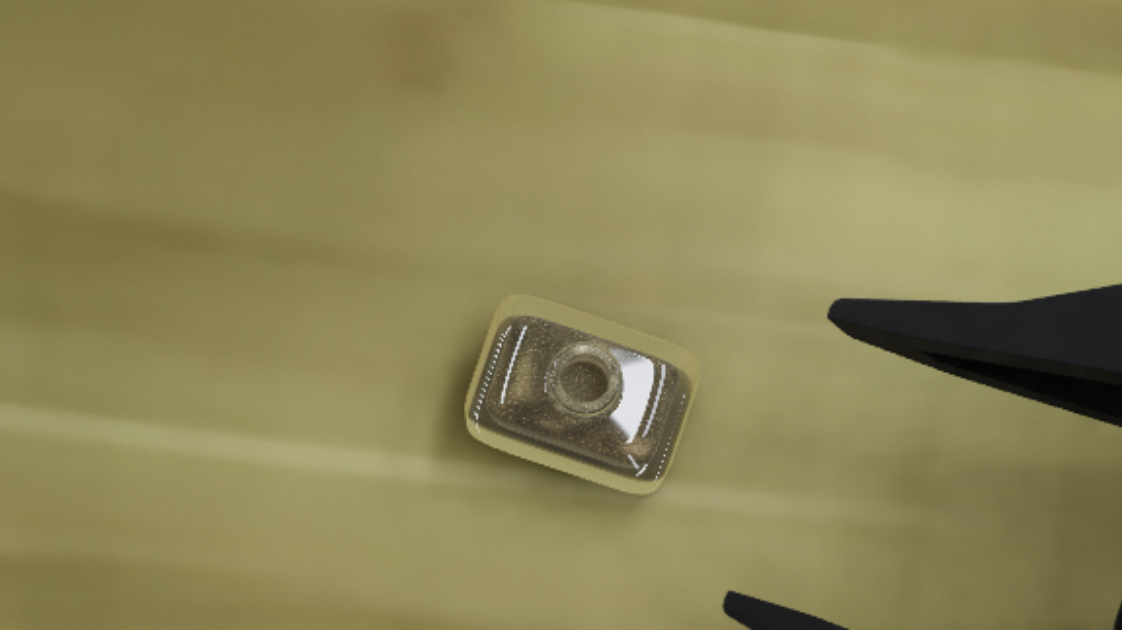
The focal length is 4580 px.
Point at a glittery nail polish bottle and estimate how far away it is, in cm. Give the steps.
Position in the image: (592, 422)
Edge pixels: (478, 360), (682, 428)
Size in the image = sqrt((682 - 478)^2 + (428 - 360)^2) = 215 px
True size: about 3.5 cm
Distance from the camera = focal length * true size / size in the image = 4580 * 3.5 / 215 = 74.6 cm
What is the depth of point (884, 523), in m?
0.766
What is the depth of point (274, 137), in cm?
77.1
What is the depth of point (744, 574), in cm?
76.5
